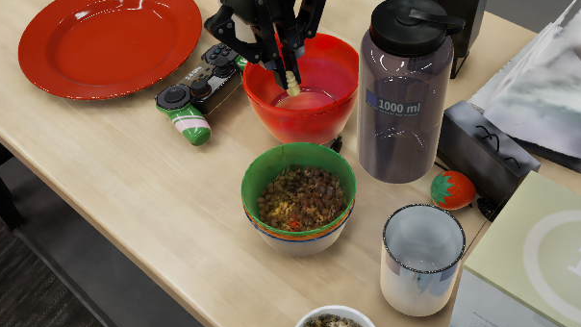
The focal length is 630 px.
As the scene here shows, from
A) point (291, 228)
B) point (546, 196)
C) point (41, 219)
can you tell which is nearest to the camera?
point (546, 196)

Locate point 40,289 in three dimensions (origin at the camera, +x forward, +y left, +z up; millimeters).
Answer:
(1777, 700, -352)

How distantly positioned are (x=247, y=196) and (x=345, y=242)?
0.117m

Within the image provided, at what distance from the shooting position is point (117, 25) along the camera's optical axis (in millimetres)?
933

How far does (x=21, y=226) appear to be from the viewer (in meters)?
1.909

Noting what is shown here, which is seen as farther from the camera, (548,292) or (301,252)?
(301,252)

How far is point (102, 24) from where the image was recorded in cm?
93.8

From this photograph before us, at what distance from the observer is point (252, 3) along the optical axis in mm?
586

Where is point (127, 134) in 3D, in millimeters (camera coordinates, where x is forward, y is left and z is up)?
(800, 206, 37)

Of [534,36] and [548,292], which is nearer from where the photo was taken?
[548,292]

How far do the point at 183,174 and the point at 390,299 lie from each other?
289 millimetres

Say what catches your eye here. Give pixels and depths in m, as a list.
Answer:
- dark water bottle [416,115]: 0.626 m
- red plate [88,45]: 0.908 m
- white cup [409,244]: 0.636 m
- small beige cylinder [291,83]: 0.643 m
- crumpled bag [560,113]: 0.714 m

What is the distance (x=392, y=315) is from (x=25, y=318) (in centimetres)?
140.0

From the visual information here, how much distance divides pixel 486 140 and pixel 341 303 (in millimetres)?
225

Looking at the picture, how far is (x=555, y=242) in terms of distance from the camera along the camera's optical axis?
1.599ft

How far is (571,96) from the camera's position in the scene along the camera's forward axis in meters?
0.711

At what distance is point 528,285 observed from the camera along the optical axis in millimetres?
468

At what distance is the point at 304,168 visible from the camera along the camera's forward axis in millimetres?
704
